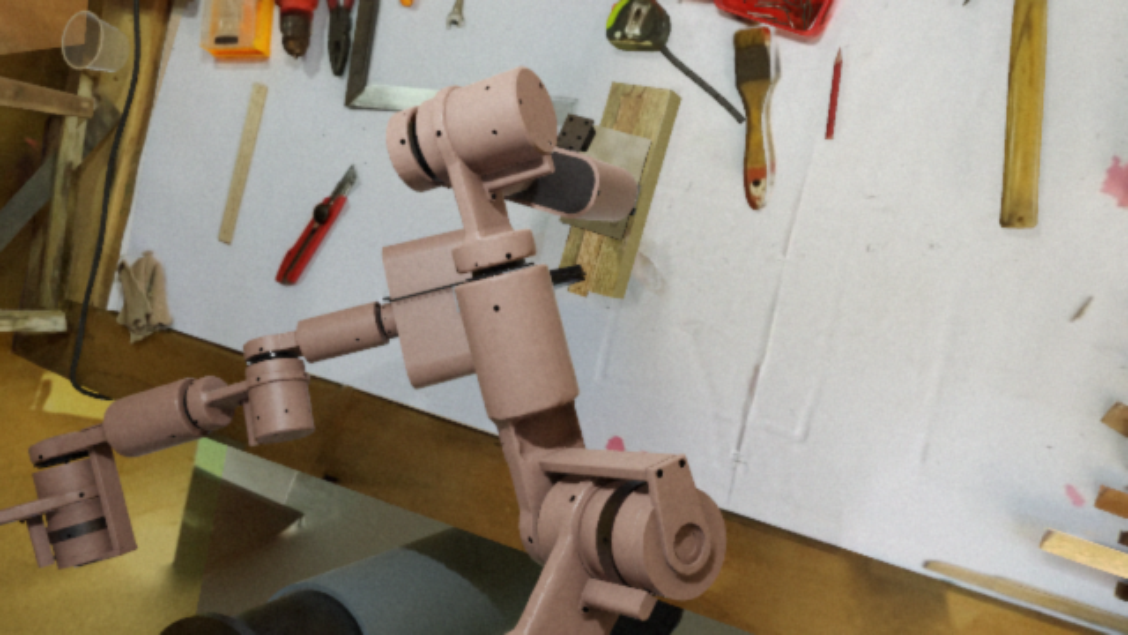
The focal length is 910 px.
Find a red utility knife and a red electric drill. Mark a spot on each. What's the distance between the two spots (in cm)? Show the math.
Red utility knife: at (319, 231), depth ≈ 112.0 cm
Red electric drill: at (295, 16), depth ≈ 110.5 cm
Gap across the image ≈ 26.0 cm
Depth gap = 112.0 - 110.5 = 1.5 cm
Distance = sqrt(gap across the image^2 + depth gap^2) = sqrt(26.0^2 + 1.5^2) = 26.0 cm
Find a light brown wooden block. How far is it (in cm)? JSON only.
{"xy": [656, 108], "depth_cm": 92.5}
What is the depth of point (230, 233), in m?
1.192
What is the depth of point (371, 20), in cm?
110.2
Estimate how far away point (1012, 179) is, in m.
0.803
